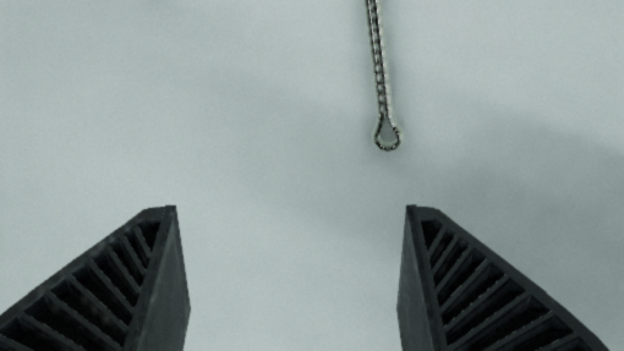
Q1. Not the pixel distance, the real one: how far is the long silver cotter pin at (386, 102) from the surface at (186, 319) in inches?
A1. 3.3 in

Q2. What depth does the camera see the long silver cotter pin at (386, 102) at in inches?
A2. 6.7 in

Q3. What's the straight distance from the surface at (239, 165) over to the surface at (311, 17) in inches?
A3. 2.1 in

